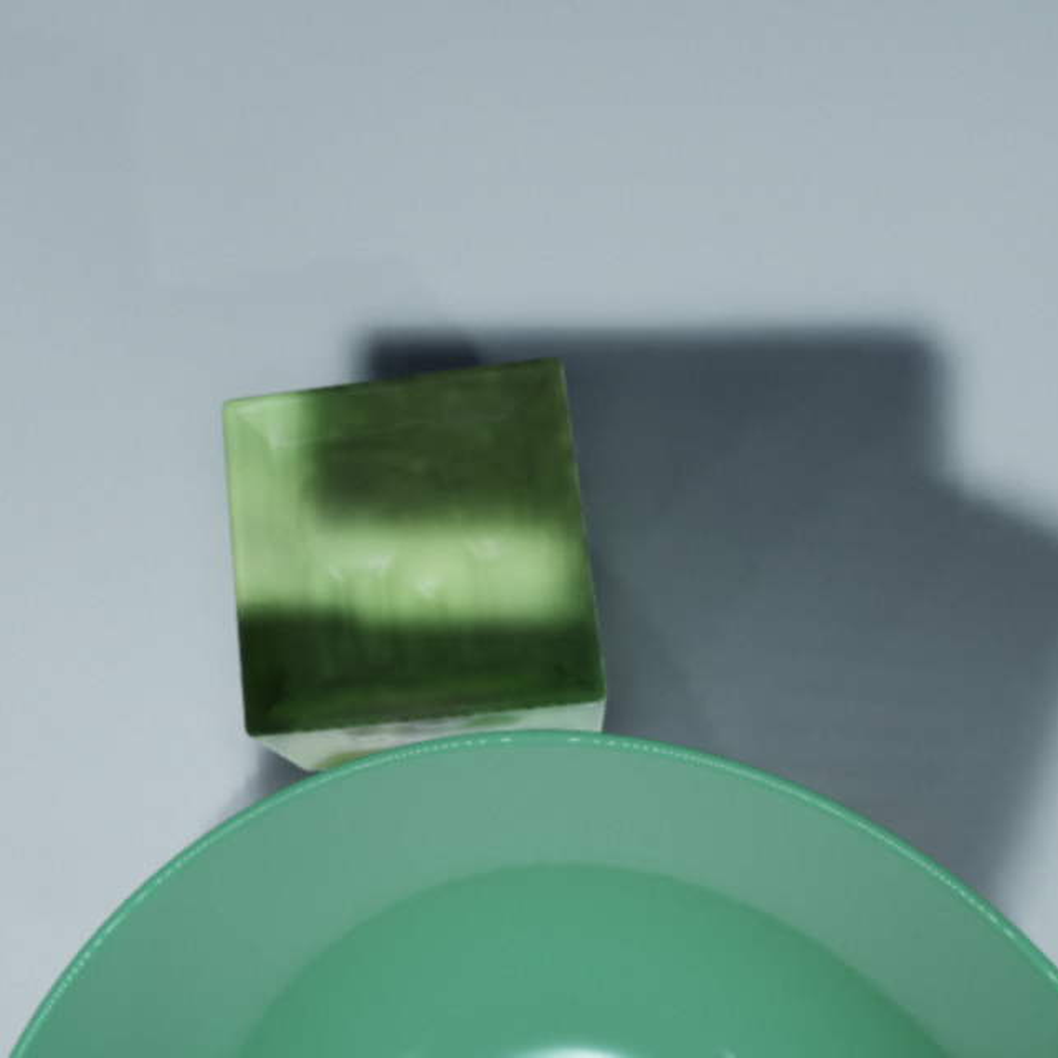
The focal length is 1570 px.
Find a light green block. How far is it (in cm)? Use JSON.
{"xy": [381, 625], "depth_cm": 23.9}
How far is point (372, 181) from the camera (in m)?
0.314
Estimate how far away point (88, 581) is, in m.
0.302
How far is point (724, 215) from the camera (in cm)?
30.1
